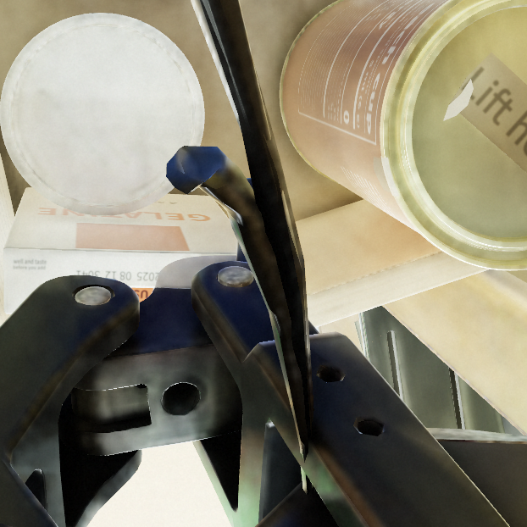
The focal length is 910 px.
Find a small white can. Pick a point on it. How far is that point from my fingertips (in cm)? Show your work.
Where the fingertips would meet: at (419, 224), depth ≈ 17.0 cm
Small white can: at (116, 115), depth ≈ 28.8 cm
Ahead = object depth − fingertip depth = 28.8 − 17.0 = 11.8 cm
Right of the fingertips ≈ -7.3 cm
Down from the fingertips ≈ -3.4 cm
Straight-line distance = √(ahead² + right² + down²) = √(11.8² + (-7.3)² + (-3.4)²) = 14.3 cm
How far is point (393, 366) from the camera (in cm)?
59.2
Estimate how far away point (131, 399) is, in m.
0.12
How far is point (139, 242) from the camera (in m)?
0.27
